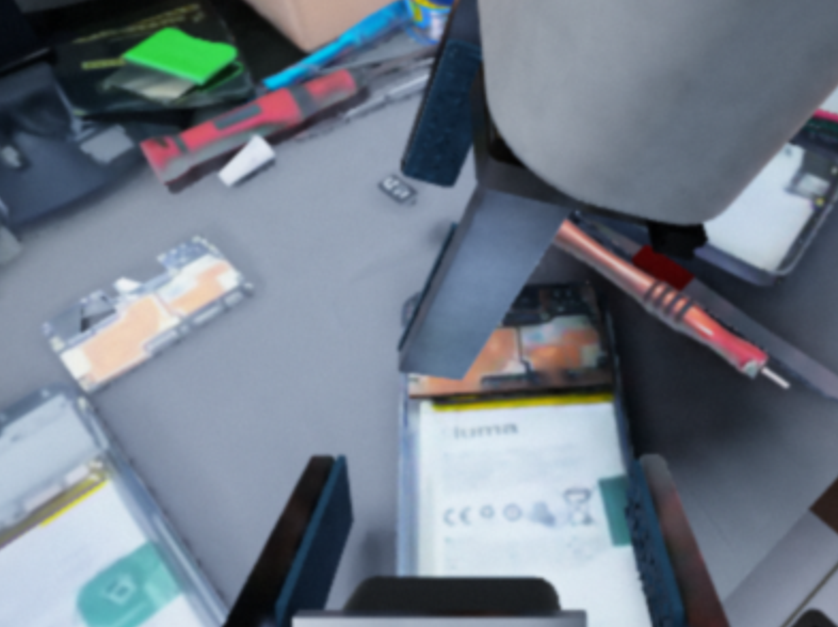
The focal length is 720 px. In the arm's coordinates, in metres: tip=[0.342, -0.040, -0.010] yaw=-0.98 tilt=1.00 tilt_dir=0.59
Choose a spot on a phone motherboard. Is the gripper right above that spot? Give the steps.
Phone motherboard: pixel (192, 274)
Spot straight below the gripper: (491, 527)
Error right in the picture ≈ -0.113 m
Error up in the picture ≈ 0.100 m
Picture right, in the arm's axes = (cos(yaw), sin(yaw)) = (cos(-0.98), sin(-0.98)) = (0.557, -0.830)
Picture up, in the arm's axes = (-sin(yaw), cos(yaw)) = (0.830, 0.557)
Move = error right * picture right + error up * picture up = -0.113 * (0.557, -0.830) + 0.100 * (0.830, 0.557) = (0.020, 0.149) m
New position = tip + move = (0.342, -0.040) + (0.020, 0.149) = (0.362, 0.109) m
Length of the move = sqrt(0.020^2 + 0.149^2) = 0.150 m
Lined up (within 0.02 m)? 0.150 >= 0.02, so no
